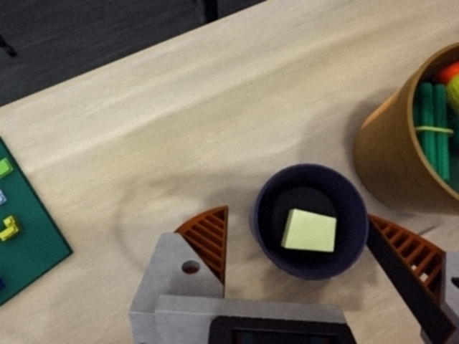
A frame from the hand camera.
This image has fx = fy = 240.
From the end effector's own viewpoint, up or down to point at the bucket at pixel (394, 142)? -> Up, in its own frame.
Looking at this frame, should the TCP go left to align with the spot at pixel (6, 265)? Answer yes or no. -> Yes.
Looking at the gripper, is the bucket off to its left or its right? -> Right for the bucket.
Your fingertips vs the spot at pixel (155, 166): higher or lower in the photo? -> In the photo, the fingertips appear lower than the spot at pixel (155, 166).
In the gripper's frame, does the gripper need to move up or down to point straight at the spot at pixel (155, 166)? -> You'd move up.
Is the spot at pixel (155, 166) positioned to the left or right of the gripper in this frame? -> Should be left.
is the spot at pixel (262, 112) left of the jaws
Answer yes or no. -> Yes.
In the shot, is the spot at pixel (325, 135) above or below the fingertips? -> In the shot, the spot at pixel (325, 135) is above the fingertips.
